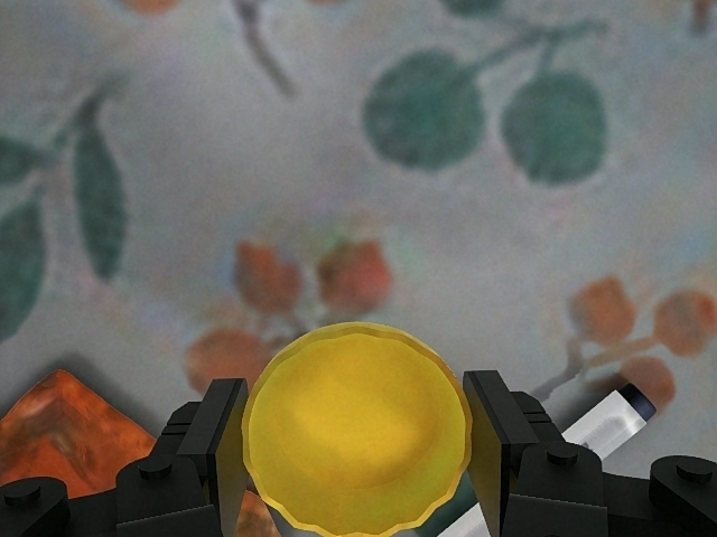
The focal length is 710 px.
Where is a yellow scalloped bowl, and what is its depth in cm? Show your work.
Position in the image: (364, 416)
Opposite edges: (241, 429), (471, 429)
Size in pixels = 471 - 241 = 230 px
True size ~ 4.8 cm
Distance = focal length * true size / size in pixels = 710 * 4.8 / 230 = 14.8 cm
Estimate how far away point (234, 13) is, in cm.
20.4
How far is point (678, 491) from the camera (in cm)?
10.1
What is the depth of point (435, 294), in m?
0.22
